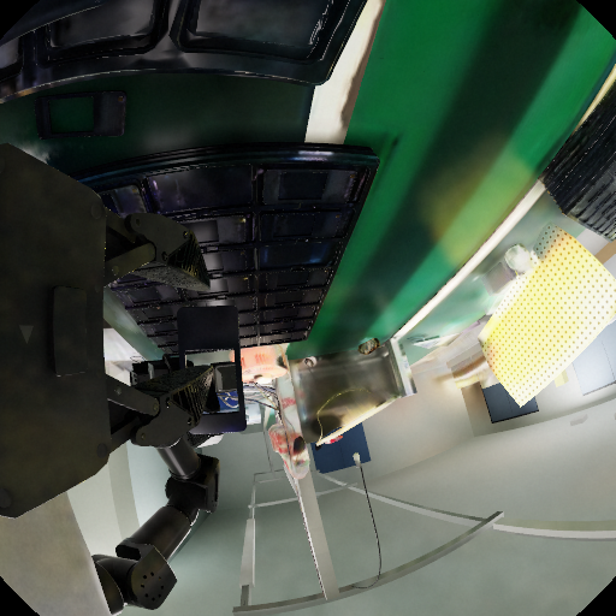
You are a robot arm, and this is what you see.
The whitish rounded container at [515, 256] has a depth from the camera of 58 centimetres.
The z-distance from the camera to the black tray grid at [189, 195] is 28 centimetres.
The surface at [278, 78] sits 10 centimetres from the camera.
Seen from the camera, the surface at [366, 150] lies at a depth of 29 centimetres.
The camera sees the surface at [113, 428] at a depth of 8 centimetres.
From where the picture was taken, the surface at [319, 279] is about 50 centimetres away.
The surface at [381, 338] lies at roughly 104 centimetres from the camera.
